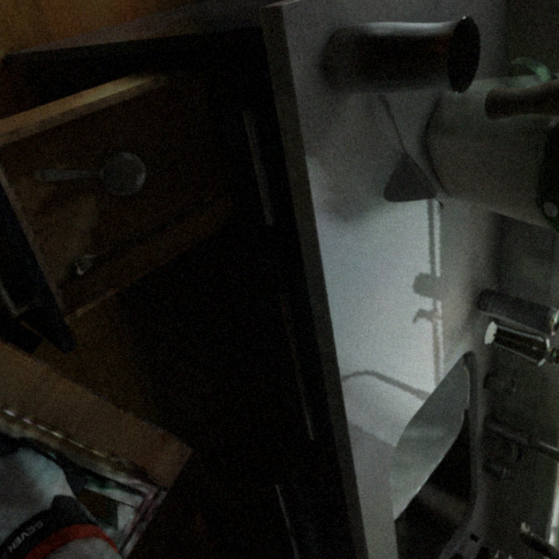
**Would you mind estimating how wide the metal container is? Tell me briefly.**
Probably around 0.074 m.

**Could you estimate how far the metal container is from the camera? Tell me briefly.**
It's about 0.548 m away.

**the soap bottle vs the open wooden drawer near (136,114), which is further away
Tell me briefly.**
Probably the soap bottle.

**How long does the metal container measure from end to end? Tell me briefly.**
It comes to about 0.175 m.

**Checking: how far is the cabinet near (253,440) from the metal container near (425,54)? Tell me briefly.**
0.988 m

